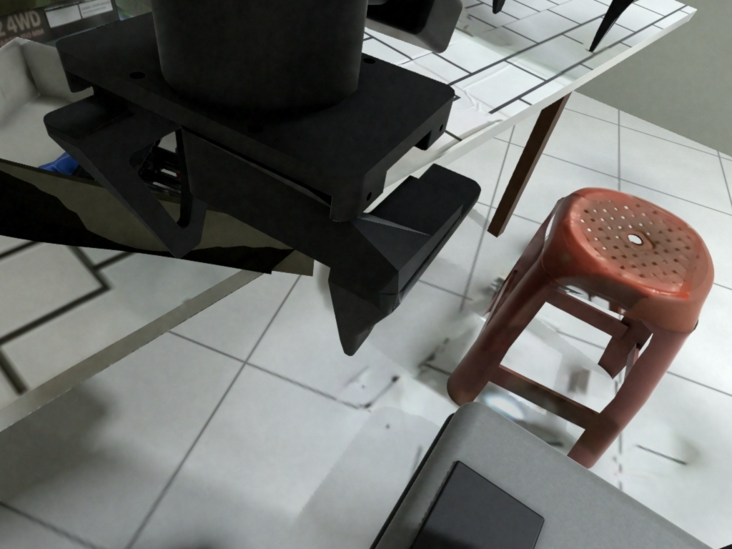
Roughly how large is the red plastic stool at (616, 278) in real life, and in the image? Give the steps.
Physical span: about 41.9 cm
Edges: (534, 404), (663, 208)
Apparent span = sqrt((663 - 534)^2 + (404 - 208)^2) = 235 px
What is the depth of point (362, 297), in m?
0.133
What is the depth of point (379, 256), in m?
0.124
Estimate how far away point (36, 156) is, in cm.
36.7
